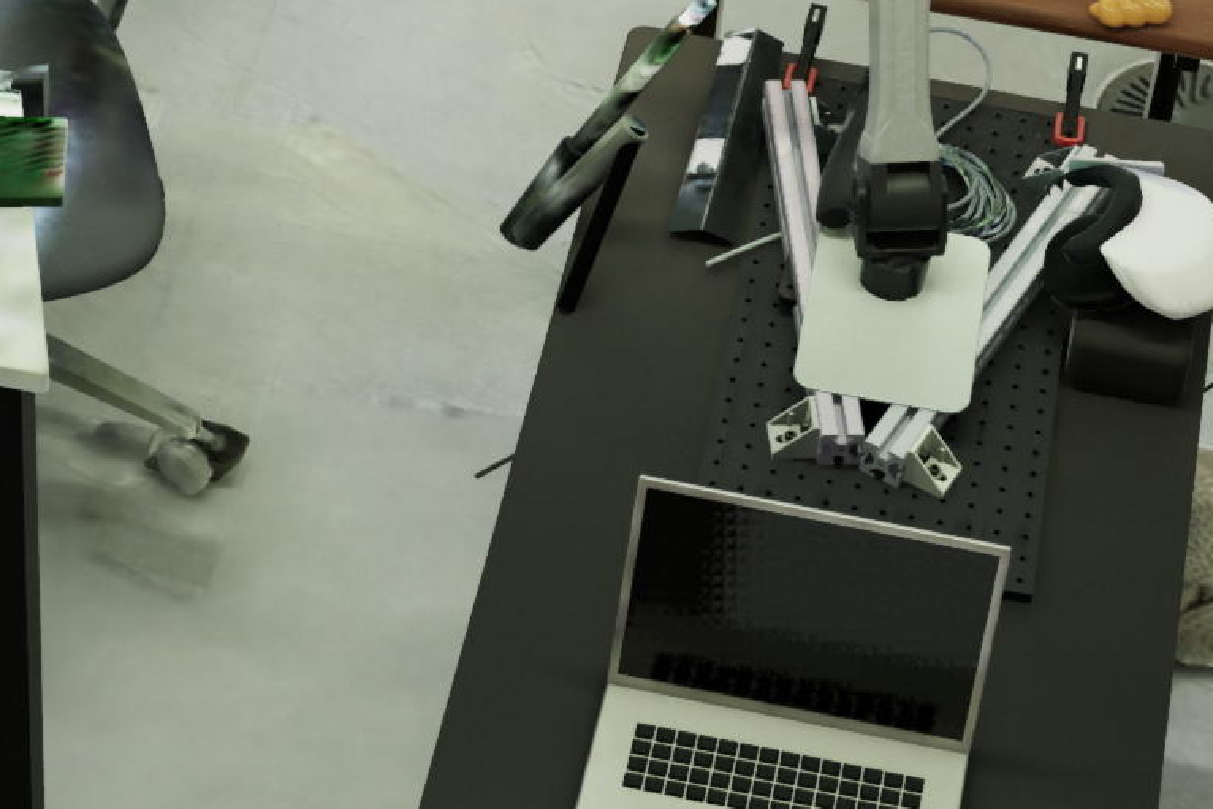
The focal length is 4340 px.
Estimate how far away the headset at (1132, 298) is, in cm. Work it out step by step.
Actual size ≈ 21.5 cm
Opposite edges: (1125, 393), (1143, 161)
Size in pixels = √((1143 − 1125)² + (393 − 161)²) = 233 px
Depth = focal length × actual size / size in pixels = 4340 × 21.5 / 233 = 400.5 cm
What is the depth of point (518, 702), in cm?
363.4
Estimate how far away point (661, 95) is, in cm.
419.5
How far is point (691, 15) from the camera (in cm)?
397.3
